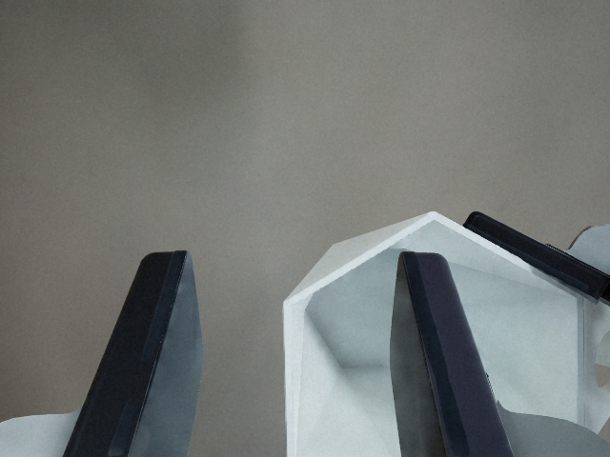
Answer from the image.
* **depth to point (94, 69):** 28 cm
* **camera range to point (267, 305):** 37 cm
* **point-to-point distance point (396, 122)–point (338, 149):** 4 cm
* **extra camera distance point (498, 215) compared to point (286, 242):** 7 cm
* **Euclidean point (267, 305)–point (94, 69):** 18 cm
